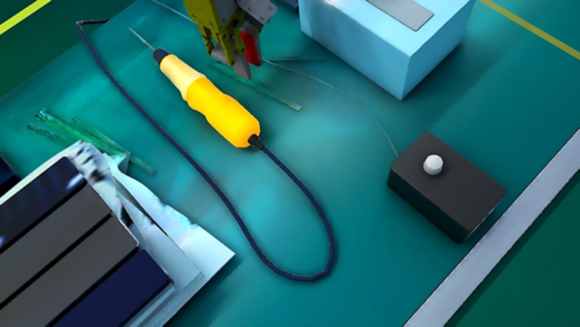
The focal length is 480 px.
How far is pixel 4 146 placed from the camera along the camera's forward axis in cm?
64.9

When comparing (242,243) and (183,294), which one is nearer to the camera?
(183,294)

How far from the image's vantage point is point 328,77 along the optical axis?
65.4 centimetres

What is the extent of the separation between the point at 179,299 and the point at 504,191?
363mm

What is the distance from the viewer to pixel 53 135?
64.8 centimetres

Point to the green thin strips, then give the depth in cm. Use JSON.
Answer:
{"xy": [83, 133], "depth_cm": 64.5}

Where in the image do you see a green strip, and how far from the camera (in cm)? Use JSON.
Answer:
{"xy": [260, 88], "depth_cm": 65.3}

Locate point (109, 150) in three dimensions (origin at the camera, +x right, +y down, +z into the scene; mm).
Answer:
(-236, -17, 630)

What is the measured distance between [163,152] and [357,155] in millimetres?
249

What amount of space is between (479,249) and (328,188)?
18.0cm

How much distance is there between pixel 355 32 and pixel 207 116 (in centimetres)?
21.2

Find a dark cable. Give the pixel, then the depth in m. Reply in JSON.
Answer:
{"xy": [238, 217], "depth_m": 0.568}

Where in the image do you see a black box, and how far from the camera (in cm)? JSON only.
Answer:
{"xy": [455, 192], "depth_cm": 51.4}

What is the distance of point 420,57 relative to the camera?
0.576 metres

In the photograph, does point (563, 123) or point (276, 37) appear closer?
point (563, 123)

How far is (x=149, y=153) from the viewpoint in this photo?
0.625 m

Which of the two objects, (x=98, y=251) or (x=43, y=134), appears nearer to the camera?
(x=98, y=251)

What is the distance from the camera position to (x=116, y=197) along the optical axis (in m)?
0.534

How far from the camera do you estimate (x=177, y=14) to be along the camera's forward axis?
730mm

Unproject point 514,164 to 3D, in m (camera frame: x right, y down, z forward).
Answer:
(0.268, 0.001, 0.575)

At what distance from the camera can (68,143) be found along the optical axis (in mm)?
640
